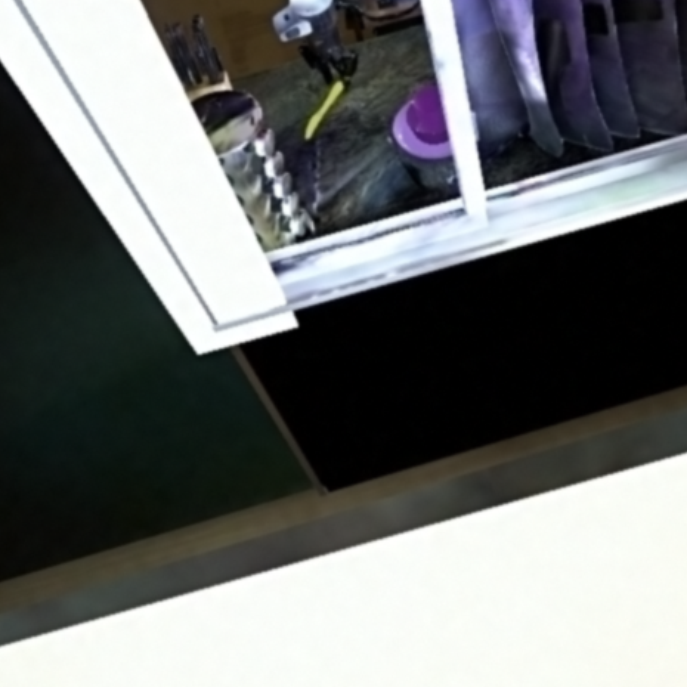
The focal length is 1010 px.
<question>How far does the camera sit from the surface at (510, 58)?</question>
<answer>5.7 feet</answer>
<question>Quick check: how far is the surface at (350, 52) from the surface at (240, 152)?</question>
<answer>1.6 feet</answer>
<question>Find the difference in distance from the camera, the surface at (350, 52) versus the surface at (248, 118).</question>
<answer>1.2 feet</answer>
